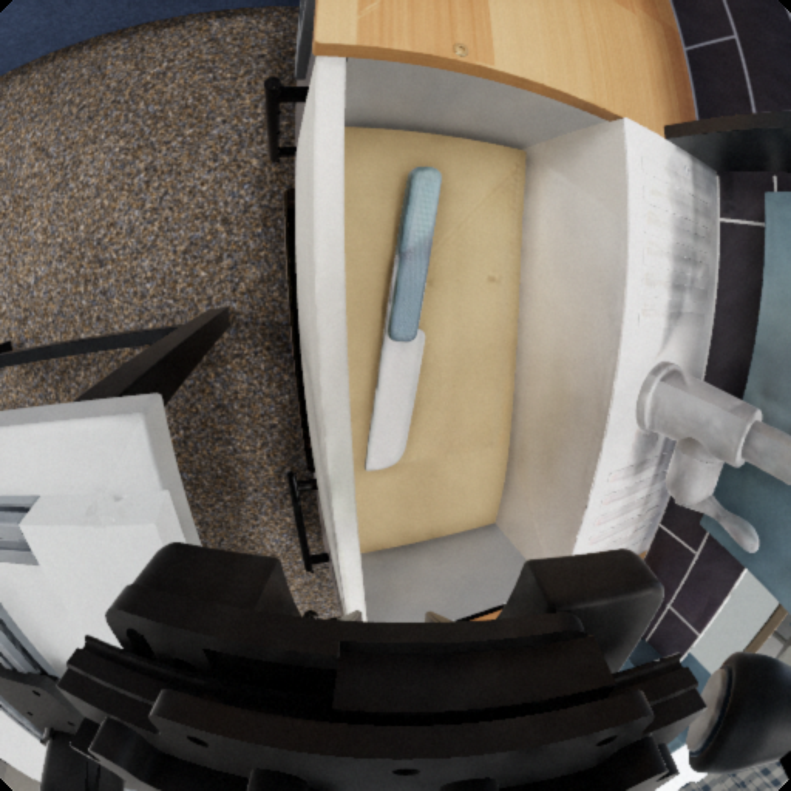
> How big is the sideways gap from the hand to the faucet lever, and which way (centimetres)?
About 17.3 centimetres right.
> Give the depth of point 403,289 relative to the camera. (in centimetres)
About 22.5 centimetres from the camera.
> Gripper needs to go left or right to reach point 513,102?
I'd say right.
